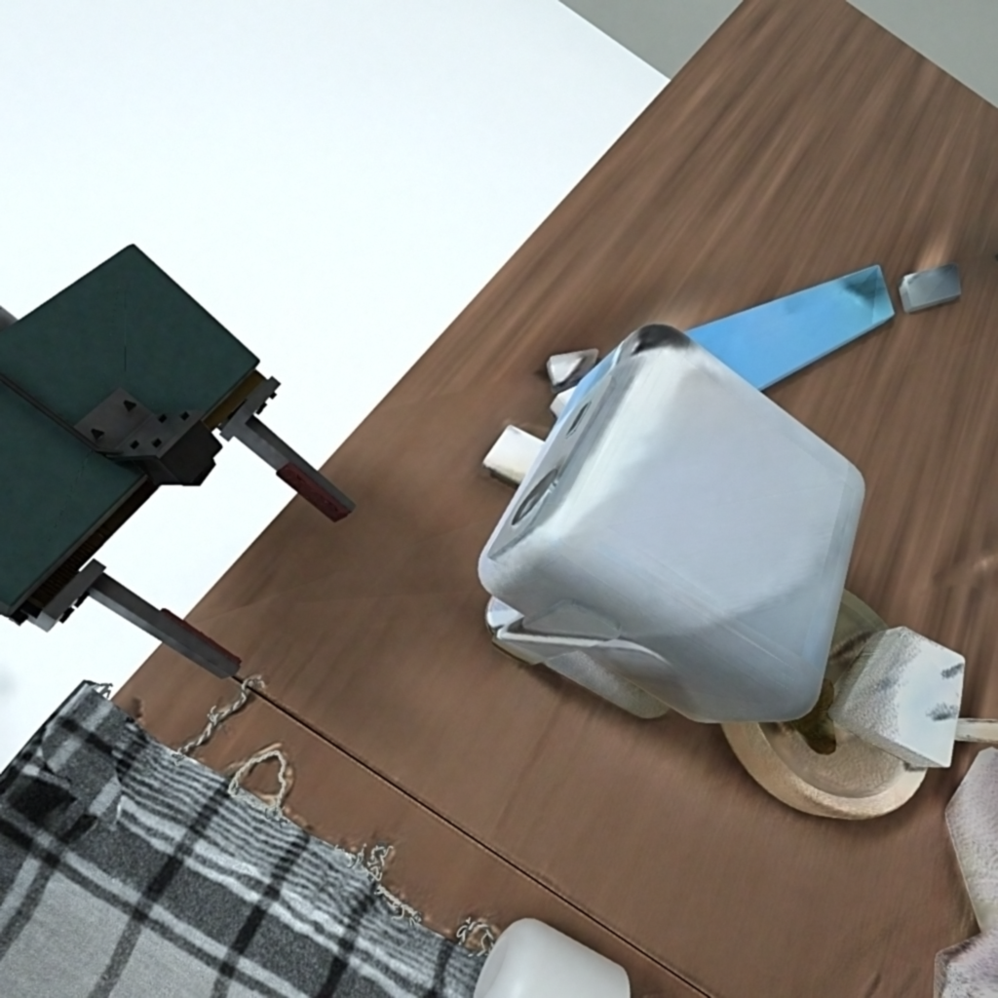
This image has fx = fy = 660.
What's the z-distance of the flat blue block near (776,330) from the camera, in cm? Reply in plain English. It's roughly 64.9 cm from the lens.
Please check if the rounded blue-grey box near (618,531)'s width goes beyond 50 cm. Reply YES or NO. NO
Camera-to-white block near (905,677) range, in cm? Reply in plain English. Looks like 48.6 cm.
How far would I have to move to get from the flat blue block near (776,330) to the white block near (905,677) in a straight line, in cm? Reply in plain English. My estimate is 33.9 cm.
